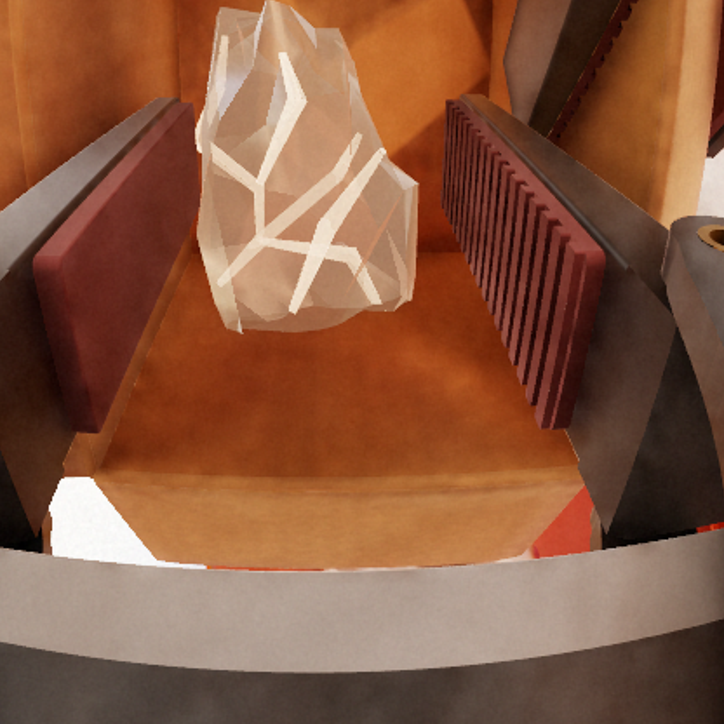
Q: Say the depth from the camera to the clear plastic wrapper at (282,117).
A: I'd estimate 14 centimeters.
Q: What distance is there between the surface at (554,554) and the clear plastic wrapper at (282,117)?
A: Just about 21 centimeters.
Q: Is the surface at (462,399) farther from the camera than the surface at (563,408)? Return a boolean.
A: True
